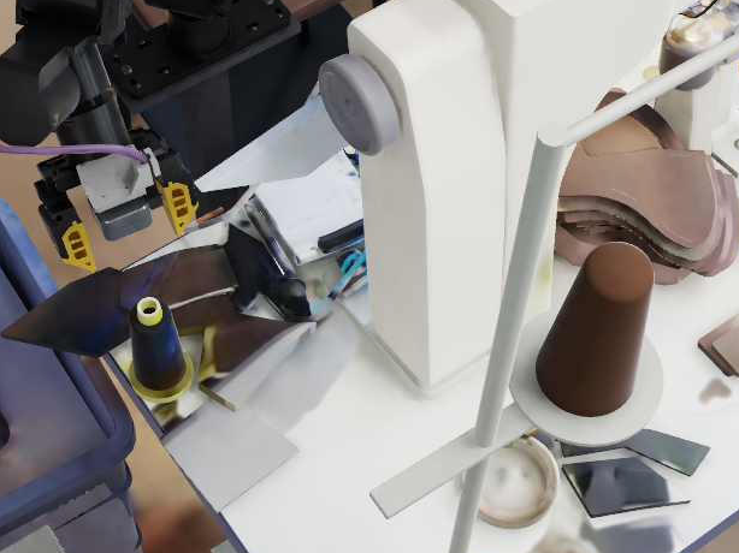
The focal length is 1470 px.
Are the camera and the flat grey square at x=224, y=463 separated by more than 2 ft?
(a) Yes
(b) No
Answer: a
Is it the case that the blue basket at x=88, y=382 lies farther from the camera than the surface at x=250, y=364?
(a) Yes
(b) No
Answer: a
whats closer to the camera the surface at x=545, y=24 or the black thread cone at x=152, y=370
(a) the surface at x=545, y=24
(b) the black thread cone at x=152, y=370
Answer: a
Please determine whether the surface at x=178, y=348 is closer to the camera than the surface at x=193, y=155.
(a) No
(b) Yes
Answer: b
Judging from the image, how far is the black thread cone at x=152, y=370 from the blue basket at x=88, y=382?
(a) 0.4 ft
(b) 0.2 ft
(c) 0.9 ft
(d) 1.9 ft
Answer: c
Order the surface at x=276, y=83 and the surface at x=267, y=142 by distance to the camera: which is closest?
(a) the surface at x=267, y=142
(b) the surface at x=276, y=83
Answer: a
